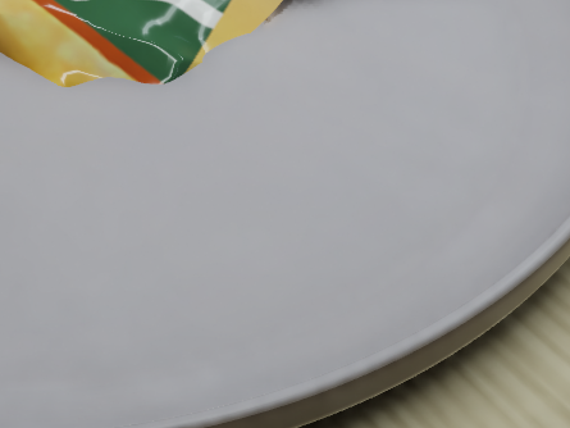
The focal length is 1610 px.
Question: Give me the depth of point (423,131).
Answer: Roughly 0.361 meters from the viewpoint.

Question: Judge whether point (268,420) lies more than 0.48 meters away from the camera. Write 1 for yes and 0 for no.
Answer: 0

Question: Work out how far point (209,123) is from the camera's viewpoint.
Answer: The depth is 0.363 meters.

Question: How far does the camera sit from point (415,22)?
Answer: It's roughly 0.392 meters from the lens.

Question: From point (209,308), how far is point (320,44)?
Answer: Close to 0.090 meters.

